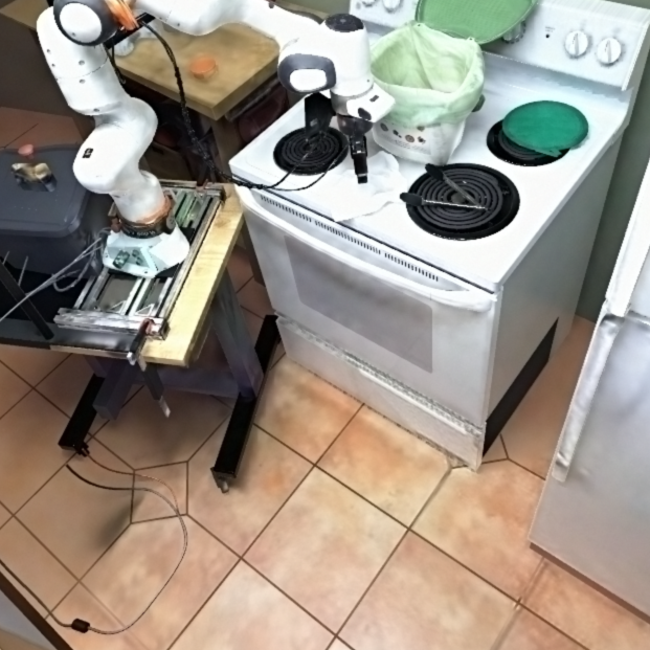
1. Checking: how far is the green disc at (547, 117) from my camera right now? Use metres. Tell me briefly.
About 1.57 m from the camera.
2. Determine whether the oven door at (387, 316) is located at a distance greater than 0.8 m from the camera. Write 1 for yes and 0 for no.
1
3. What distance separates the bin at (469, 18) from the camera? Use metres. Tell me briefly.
Depth: 1.51 m.
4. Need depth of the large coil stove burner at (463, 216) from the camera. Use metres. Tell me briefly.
1.43 m or so.
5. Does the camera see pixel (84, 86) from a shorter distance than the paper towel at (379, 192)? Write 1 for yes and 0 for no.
1
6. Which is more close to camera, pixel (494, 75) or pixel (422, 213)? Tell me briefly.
I'd say pixel (422, 213).
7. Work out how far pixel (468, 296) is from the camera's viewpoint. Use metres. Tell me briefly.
Pixel (468, 296) sits about 1.37 m away.
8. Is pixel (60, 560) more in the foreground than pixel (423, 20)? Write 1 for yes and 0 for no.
0
